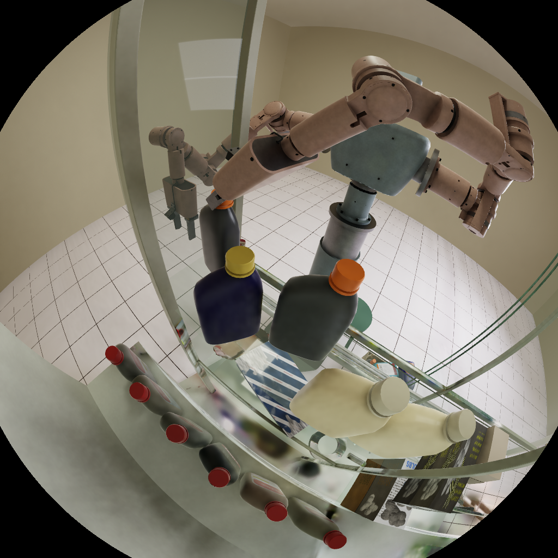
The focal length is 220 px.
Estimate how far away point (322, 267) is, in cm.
86.3
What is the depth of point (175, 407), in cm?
48.7
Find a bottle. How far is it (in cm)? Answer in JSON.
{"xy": [191, 430], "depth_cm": 36.1}
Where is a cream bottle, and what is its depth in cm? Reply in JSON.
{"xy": [347, 410], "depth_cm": 21.5}
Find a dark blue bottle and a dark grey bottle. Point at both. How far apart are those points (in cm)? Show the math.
Dark blue bottle: at (229, 310), depth ~ 34.7 cm
Dark grey bottle: at (313, 328), depth ~ 34.3 cm
Difference in the image plane ~ 14.0 cm
Depth difference = 34.7 - 34.3 = 0.4 cm
Distance = sqrt(difference in the image plane**2 + depth difference**2) = sqrt(14.0**2 + 0.4**2) = 14.0 cm
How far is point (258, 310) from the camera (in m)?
0.390
